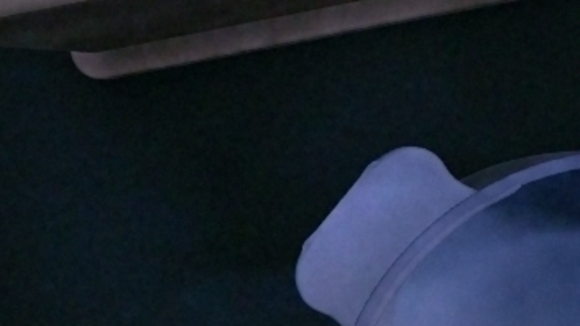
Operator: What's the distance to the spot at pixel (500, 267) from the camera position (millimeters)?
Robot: 146mm or so.
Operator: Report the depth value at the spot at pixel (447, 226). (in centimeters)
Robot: About 9.4cm.
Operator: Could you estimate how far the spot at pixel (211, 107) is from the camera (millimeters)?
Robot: Looks like 158mm.
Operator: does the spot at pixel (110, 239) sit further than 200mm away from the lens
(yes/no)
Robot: No.
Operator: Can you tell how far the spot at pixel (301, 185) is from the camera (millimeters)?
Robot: Its depth is about 159mm.
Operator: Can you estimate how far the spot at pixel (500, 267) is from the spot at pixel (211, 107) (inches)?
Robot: Close to 4.2in.
